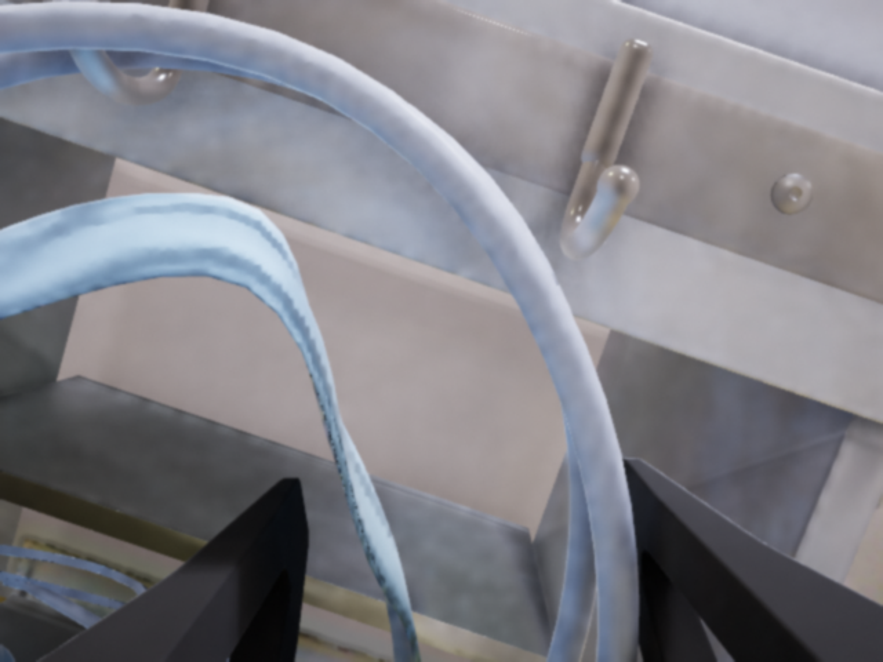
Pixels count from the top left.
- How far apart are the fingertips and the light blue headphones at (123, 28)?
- About 85mm
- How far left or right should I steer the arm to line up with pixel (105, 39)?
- 47mm left
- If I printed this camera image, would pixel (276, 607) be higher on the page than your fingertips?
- No
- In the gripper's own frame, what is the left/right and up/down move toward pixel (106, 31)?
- 46mm left, then 72mm up
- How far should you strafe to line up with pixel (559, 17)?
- 20mm right
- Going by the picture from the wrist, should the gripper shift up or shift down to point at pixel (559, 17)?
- Up
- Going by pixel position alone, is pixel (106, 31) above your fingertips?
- Yes
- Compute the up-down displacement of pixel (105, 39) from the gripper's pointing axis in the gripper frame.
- 71mm up
